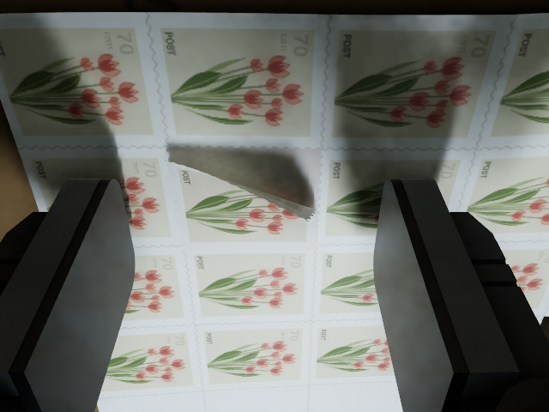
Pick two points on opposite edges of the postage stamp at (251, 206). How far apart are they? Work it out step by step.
Actual size ≈ 2.3 cm
Edges: (176, 206), (305, 206)
Size in the image = 305 - 176 = 129 px
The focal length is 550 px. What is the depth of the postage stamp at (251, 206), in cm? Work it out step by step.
Distance from the camera = focal length * actual size / size in the image = 550 * 2.3 / 129 = 9.8 cm
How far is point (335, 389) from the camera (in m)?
0.13
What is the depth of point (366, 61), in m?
0.08
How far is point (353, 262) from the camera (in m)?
0.11
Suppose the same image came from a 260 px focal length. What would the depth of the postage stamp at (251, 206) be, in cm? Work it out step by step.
Distance from the camera = focal length * actual size / size in the image = 260 * 2.3 / 129 = 4.6 cm
